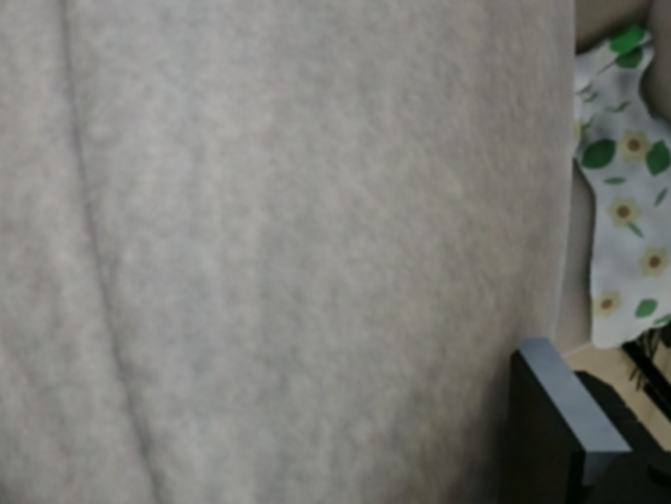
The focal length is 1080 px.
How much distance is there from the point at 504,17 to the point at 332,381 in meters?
0.062

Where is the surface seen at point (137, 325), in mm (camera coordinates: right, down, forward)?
(-19, 7, 104)

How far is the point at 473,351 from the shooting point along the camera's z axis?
0.423 feet

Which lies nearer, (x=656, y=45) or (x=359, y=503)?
(x=359, y=503)

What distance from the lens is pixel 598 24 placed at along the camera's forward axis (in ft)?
3.509

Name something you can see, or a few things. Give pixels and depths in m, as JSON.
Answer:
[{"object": "floral cloth", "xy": [630, 188], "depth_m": 1.156}]

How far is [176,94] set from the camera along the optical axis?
0.369 ft

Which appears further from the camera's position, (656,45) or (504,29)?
(656,45)

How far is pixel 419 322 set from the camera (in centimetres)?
11.9

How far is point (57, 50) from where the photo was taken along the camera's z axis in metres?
0.117

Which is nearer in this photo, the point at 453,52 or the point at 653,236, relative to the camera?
the point at 453,52

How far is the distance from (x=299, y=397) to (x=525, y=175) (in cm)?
5.5

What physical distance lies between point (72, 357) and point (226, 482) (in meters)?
0.020

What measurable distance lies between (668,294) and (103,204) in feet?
3.752

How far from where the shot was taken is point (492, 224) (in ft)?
0.443

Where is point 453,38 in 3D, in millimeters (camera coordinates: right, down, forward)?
(14, -26, 134)

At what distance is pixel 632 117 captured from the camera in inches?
45.63

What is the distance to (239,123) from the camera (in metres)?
0.113
